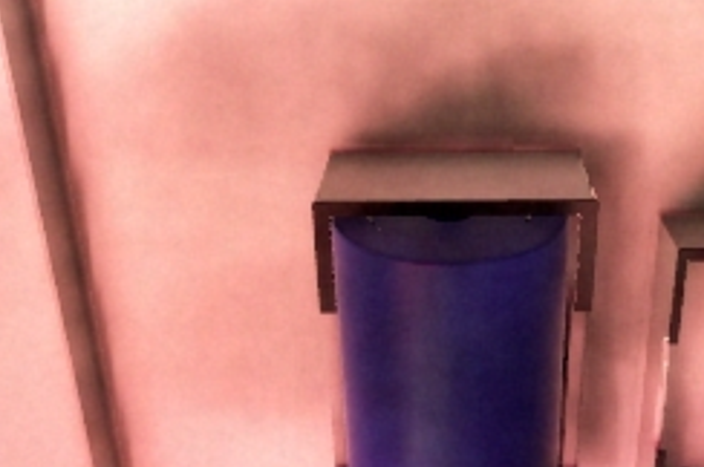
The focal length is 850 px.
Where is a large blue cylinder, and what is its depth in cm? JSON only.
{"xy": [440, 358], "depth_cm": 11.0}
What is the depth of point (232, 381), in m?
0.152
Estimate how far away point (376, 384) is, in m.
0.116
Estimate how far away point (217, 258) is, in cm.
14.2
